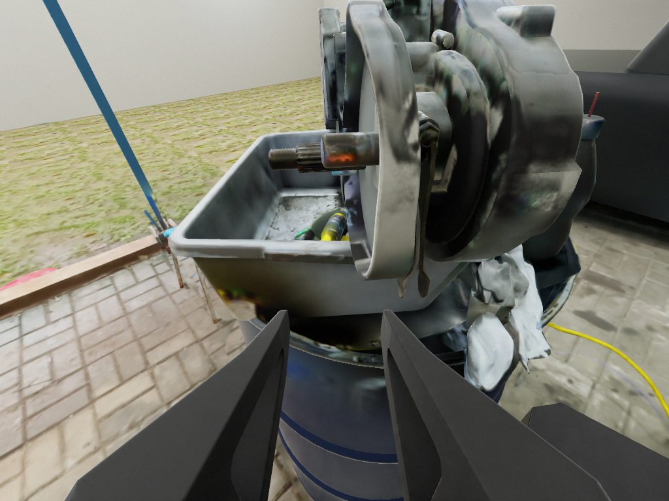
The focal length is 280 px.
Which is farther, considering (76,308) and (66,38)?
(76,308)

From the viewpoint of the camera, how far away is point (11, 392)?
114.5 centimetres

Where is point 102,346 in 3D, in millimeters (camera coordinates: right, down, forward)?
(-1060, 438, 1303)

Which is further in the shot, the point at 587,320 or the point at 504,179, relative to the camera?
the point at 587,320

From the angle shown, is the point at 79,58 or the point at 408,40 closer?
the point at 408,40

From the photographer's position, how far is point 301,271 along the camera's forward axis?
0.887 ft

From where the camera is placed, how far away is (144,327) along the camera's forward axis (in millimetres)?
1378

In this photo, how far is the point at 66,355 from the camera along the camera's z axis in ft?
4.16

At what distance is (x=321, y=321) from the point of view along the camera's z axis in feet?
1.07

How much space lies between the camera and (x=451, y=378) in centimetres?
7.0

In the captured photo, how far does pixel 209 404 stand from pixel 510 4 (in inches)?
8.28

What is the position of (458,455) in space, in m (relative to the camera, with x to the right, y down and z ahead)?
(0.022, 0.037, 0.051)

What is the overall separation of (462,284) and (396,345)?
1.029ft

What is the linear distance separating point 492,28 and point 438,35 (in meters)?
0.04

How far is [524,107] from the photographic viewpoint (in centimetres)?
11.3

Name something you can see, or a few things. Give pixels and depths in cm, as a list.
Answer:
- grey rag [499, 283]: 28.9 cm
- grey metal gearbox housing [470, 146]: 13.1 cm
- yellow handled screwdriver [336, 227]: 42.7 cm

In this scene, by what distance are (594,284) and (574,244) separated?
1.47m

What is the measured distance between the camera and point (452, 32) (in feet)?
0.50
